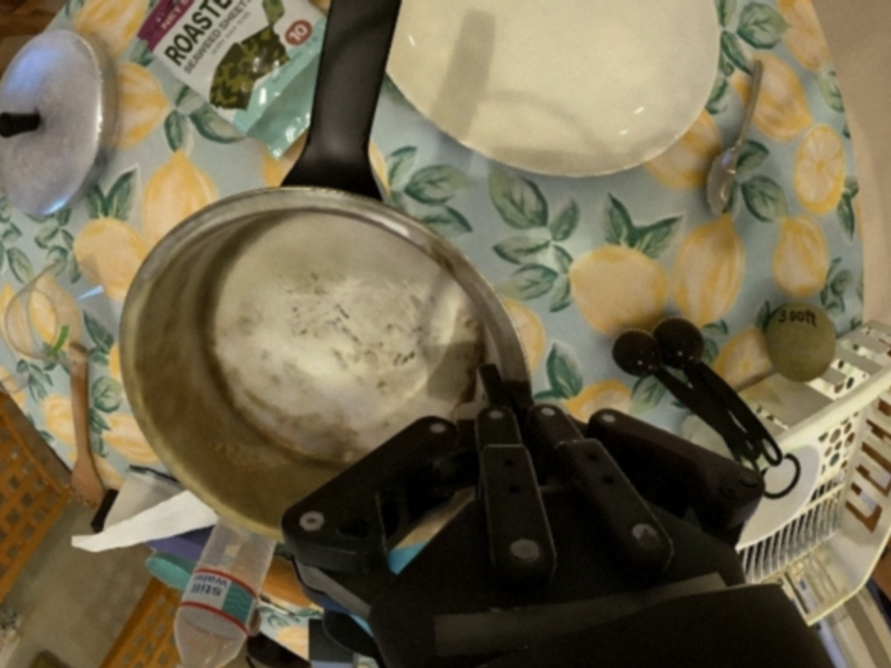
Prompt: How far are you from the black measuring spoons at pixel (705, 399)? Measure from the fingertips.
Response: 186 mm.

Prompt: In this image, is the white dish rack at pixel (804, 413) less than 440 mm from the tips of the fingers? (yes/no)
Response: Yes.

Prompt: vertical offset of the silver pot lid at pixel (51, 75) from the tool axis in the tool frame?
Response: 199 mm up.

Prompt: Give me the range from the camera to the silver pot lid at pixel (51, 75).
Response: 176 mm.

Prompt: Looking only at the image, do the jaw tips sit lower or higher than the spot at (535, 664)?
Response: Higher.

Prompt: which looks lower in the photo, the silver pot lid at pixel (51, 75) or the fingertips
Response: The fingertips.

